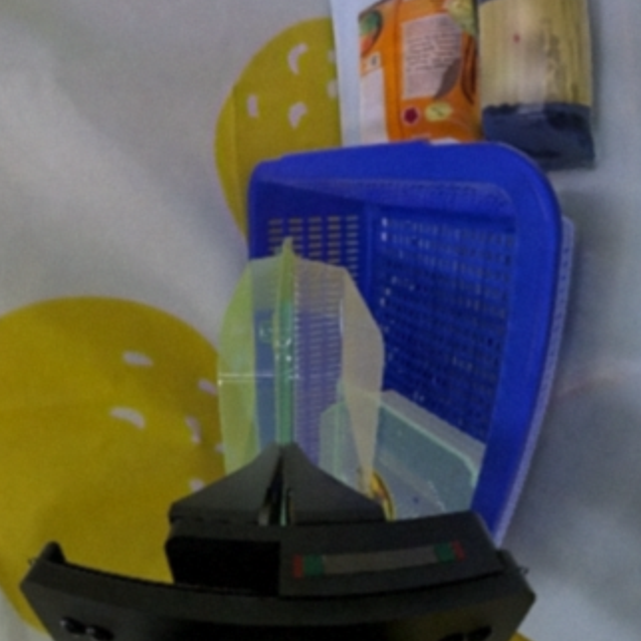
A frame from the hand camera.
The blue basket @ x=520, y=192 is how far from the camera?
approximately 12.6 centimetres

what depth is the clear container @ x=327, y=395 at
approximately 16.4 centimetres

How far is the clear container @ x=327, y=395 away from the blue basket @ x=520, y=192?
approximately 10.5 centimetres

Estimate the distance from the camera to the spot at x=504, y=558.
approximately 7.1 centimetres

